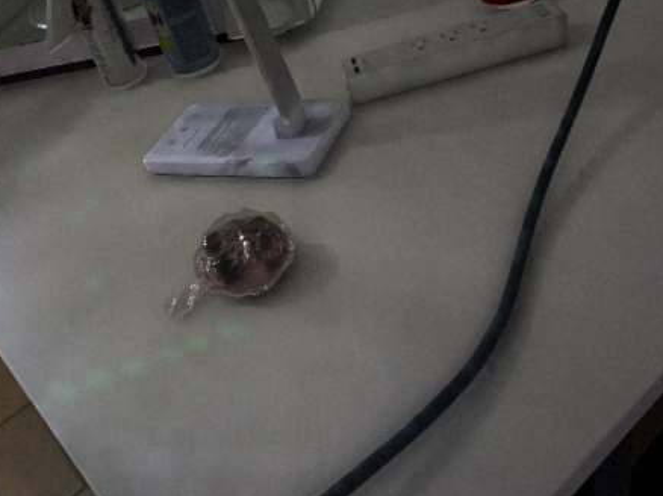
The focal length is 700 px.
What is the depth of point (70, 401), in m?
0.472
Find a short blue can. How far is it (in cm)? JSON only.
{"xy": [189, 50], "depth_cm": 80.3}
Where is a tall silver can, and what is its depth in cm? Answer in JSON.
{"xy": [93, 14], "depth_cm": 80.5}
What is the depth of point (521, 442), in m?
0.354
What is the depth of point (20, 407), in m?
1.586
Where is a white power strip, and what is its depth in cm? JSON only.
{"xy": [406, 74], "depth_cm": 64.5}
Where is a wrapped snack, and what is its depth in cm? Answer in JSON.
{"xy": [259, 242], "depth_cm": 48.1}
